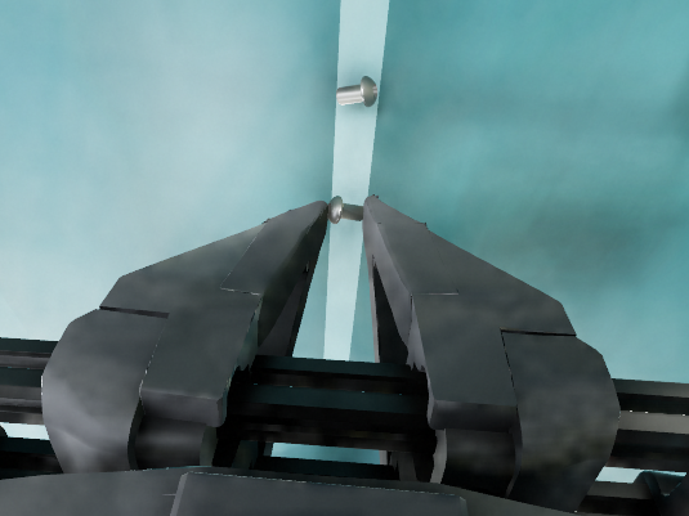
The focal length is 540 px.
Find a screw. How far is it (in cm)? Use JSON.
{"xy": [370, 92], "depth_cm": 14.1}
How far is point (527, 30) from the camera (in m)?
0.134
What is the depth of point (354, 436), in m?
0.085
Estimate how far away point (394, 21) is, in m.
0.135
